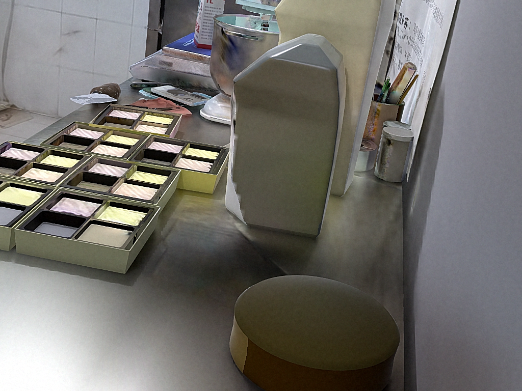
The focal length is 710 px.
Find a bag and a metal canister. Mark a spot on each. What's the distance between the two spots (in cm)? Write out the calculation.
Bag: pixel (295, 78), depth: about 119.8 cm
Metal canister: pixel (395, 144), depth: about 155.5 cm
Gap in the image plane: about 25.1 cm
Depth gap = 155.5 - 119.8 = 35.7 cm
Straight-line distance = sqrt(gap in the image plane^2 + depth gap^2) = sqrt(25.1^2 + 35.7^2) = 43.6 cm
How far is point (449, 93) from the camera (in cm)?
127.0
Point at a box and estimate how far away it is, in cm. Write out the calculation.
Position in the image: (131, 114)
Opposite edges: (97, 114), (178, 126)
Apparent span = sqrt((178 - 97)^2 + (126 - 114)^2) = 82 px
True span: about 18.6 cm
Depth = focal length * true span / apparent span = 710 * 18.6 / 82 = 161.0 cm
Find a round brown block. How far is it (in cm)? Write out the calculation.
Position in the image: (331, 333)
Opposite edges: (231, 332), (399, 332)
Apparent span = 399 - 231 = 168 px
True span: about 21.0 cm
Depth = focal length * true span / apparent span = 710 * 21.0 / 168 = 88.8 cm
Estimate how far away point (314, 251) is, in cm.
121.4
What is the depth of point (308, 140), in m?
1.22
